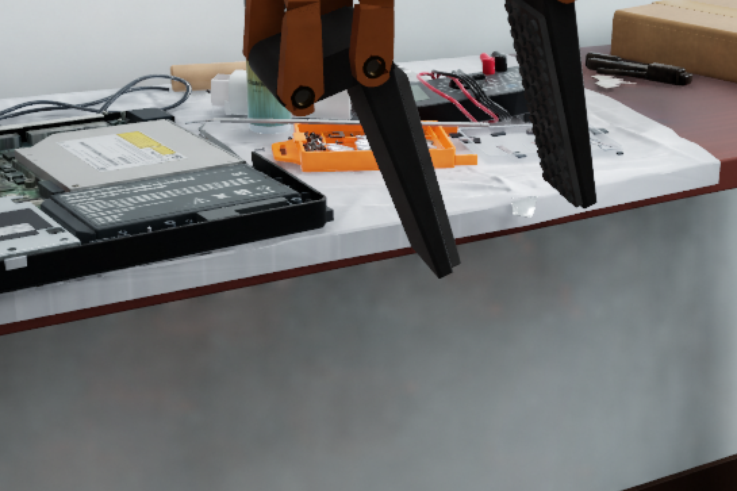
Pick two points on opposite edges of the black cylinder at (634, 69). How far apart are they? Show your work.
Actual size ≈ 11.6 cm
Endpoints: (585, 61), (692, 79)
Size in pixels = √((692 − 585)² + (79 − 61)²) = 109 px
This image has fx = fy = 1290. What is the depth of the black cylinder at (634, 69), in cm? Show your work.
Distance = focal length × actual size ÷ size in pixels = 1290 × 11.6 ÷ 109 = 137.3 cm
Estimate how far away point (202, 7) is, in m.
1.251
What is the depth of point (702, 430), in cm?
186.8
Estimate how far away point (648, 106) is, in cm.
122.1
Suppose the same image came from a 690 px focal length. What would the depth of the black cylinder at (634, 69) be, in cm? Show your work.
Distance = focal length × actual size ÷ size in pixels = 690 × 11.6 ÷ 109 = 73.4 cm
